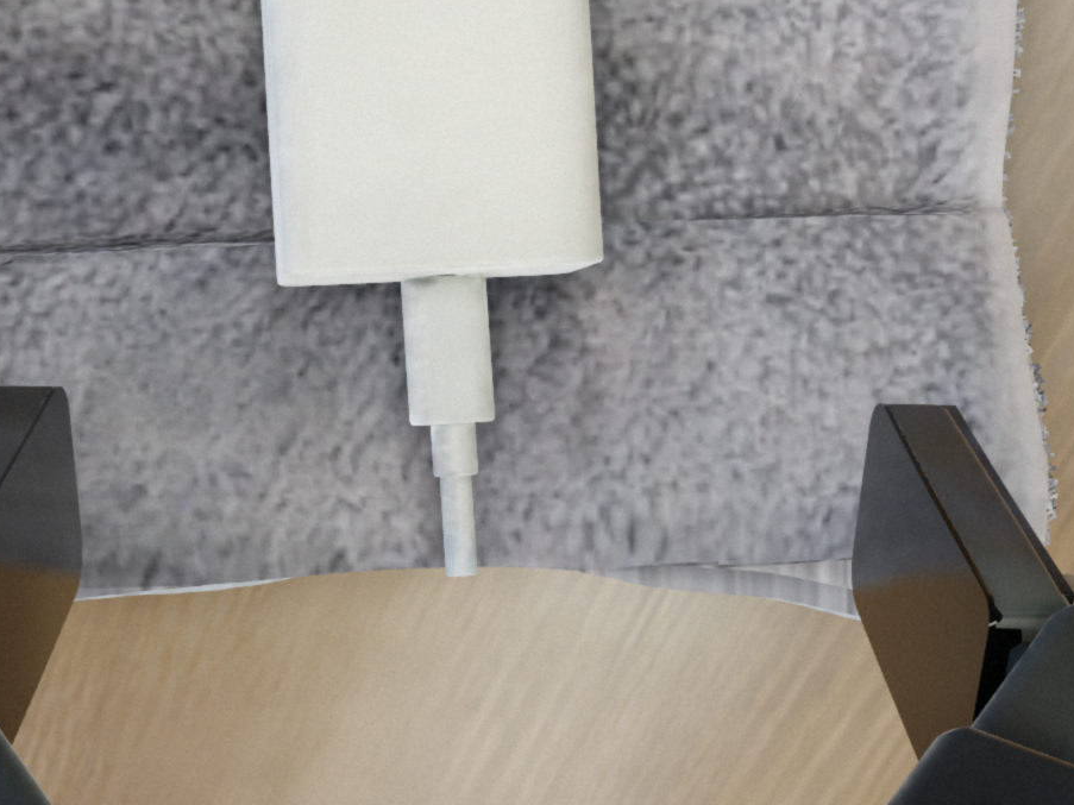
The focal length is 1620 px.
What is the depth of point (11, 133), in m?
0.215
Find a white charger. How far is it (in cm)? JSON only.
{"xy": [439, 69], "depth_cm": 18.5}
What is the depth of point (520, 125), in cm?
18.6
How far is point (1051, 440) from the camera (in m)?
0.258
